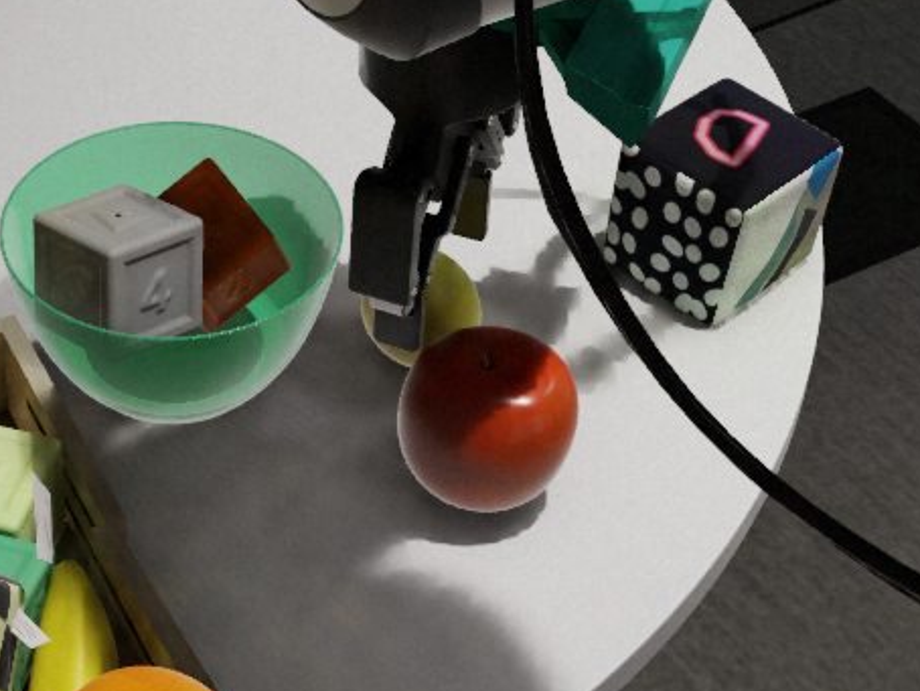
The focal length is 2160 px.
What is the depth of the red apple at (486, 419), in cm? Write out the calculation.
Actual span ≈ 7.9 cm
Endpoints: (474, 510), (500, 326)
Span in pixels = √((500 - 474)² + (510 - 326)²) = 186 px
Depth = focal length × actual span / span in pixels = 2160 × 7.9 / 186 = 91.7 cm
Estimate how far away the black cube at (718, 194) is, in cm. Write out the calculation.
Actual span ≈ 10.8 cm
Endpoints: (660, 295), (772, 103)
Span in pixels = √((772 - 660)² + (295 - 103)²) = 222 px
Depth = focal length × actual span / span in pixels = 2160 × 10.8 / 222 = 105.1 cm
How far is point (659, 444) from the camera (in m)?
0.97
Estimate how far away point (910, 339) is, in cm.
214.6
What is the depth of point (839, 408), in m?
2.07
